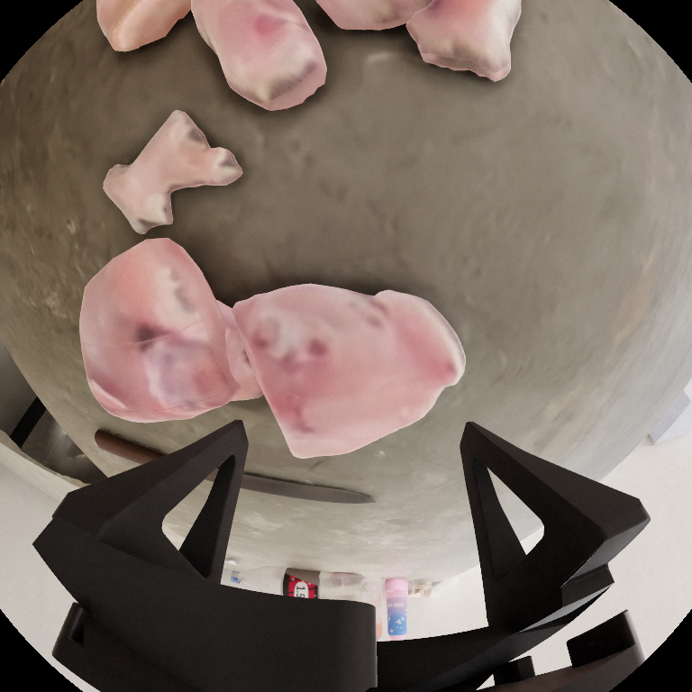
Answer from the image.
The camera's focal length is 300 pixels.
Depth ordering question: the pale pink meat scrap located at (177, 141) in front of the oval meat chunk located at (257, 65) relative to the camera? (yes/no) no
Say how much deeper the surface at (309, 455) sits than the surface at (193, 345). Approximately 0.032 metres.
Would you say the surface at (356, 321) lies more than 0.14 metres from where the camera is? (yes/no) no
